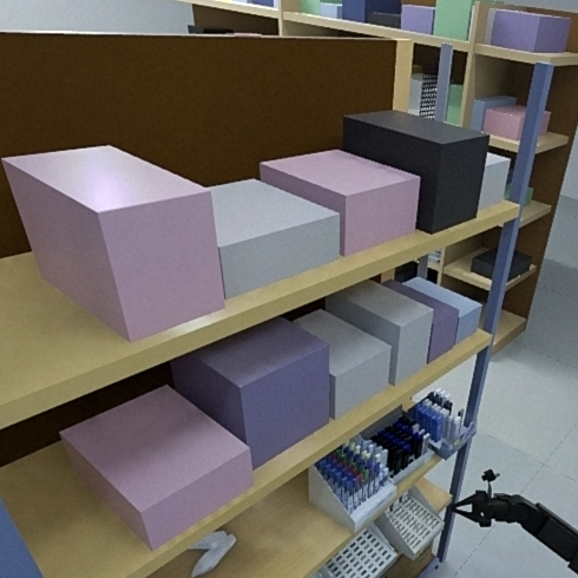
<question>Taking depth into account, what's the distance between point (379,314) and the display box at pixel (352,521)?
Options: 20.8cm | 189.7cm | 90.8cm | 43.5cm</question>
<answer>43.5cm</answer>
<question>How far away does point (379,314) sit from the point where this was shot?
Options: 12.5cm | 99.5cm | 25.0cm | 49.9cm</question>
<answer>99.5cm</answer>
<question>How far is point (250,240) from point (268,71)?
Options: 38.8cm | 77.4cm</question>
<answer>38.8cm</answer>
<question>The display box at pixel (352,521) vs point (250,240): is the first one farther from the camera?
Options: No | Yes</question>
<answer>Yes</answer>
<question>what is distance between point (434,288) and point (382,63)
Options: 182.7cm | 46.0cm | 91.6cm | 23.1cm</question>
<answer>46.0cm</answer>
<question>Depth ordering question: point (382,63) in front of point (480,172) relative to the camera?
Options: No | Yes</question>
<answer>No</answer>
